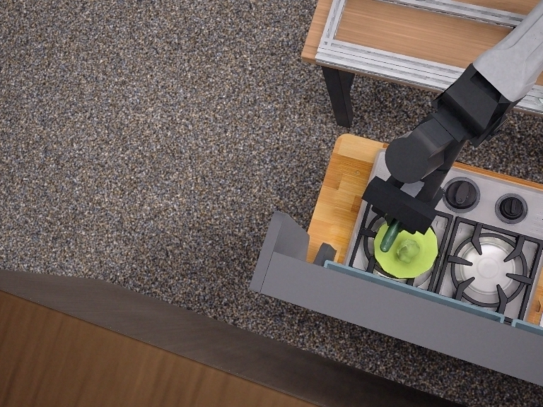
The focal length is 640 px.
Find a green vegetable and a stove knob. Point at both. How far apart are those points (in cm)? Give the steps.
Green vegetable: at (406, 245), depth ≈ 97.9 cm
Stove knob: at (510, 210), depth ≈ 99.1 cm
Offset across the image ≈ 17.1 cm
Depth offset = 99.1 - 97.9 = 1.2 cm
Distance = √(offset across the image² + depth offset²) = √(17.1² + 1.2²) = 17.1 cm
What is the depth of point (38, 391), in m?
0.875
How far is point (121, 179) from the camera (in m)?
1.722
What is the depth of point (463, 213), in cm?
102.4
